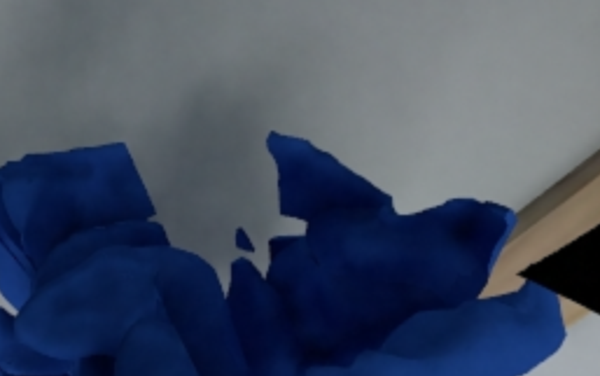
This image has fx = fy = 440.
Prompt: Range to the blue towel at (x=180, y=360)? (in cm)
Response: 8.5

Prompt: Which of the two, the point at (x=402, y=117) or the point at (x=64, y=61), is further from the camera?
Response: point at (x=402, y=117)

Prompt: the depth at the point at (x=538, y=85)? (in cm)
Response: 30.4

